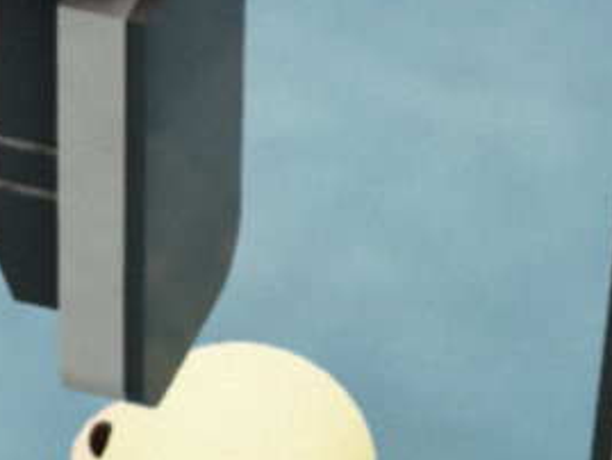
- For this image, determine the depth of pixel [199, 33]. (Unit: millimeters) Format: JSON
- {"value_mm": 422}
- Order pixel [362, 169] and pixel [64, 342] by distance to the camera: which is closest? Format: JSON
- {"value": "pixel [64, 342]"}
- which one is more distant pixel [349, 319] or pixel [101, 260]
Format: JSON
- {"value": "pixel [349, 319]"}
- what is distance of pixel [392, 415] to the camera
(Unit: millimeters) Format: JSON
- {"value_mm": 648}
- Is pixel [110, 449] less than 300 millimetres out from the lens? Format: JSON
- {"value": false}
